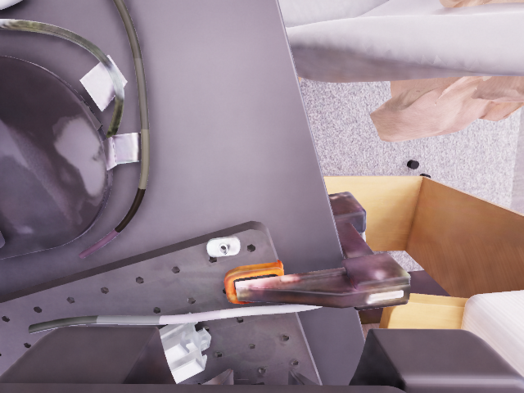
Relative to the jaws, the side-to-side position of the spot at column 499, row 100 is 17.7 cm right.
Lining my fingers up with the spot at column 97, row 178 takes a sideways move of 9.5 cm left.
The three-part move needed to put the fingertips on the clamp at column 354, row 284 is 4.9 cm right, 4.8 cm up and 1.2 cm forward.
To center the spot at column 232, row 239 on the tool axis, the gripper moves 1.7 cm left and 6.4 cm up.
